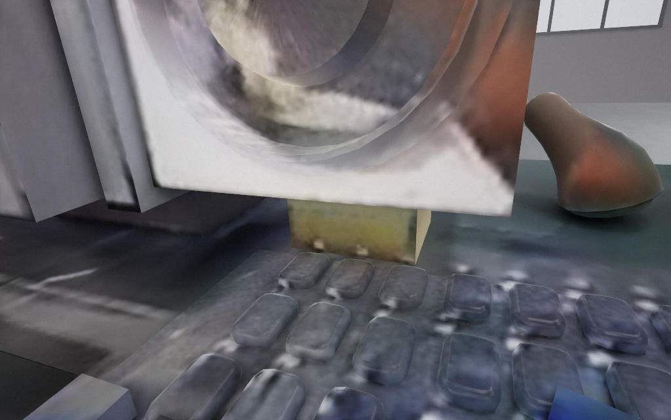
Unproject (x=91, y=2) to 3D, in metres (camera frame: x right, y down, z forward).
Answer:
(-0.124, -0.105, 0.189)

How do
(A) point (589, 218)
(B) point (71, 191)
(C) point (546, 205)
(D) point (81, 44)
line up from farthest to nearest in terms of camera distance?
(C) point (546, 205) → (A) point (589, 218) → (B) point (71, 191) → (D) point (81, 44)

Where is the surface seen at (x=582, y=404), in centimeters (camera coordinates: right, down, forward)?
(9.6, 7.6, 14.5)

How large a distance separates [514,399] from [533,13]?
0.16 m

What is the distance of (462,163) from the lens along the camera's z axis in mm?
166

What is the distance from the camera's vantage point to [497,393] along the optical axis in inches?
6.17

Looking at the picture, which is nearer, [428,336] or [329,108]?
[329,108]

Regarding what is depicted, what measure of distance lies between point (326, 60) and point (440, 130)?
5.8 centimetres

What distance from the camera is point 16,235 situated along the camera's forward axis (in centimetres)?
36.4

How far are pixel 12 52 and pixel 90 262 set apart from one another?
175 millimetres

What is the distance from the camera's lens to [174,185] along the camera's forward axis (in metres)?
0.23

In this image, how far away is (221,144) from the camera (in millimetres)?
207

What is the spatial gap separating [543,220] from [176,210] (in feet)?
1.11

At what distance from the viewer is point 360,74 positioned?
164 millimetres

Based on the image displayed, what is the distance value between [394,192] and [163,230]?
0.26 m

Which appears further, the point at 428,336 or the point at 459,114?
the point at 428,336

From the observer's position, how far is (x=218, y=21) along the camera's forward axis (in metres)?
0.16

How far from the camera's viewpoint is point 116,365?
19.4cm

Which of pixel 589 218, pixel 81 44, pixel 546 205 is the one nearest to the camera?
pixel 81 44

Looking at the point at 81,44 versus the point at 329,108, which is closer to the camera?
the point at 329,108

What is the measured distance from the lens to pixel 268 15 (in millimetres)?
148

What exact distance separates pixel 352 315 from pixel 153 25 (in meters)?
0.18

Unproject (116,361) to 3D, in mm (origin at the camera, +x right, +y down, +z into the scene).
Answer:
(-116, 80, 197)
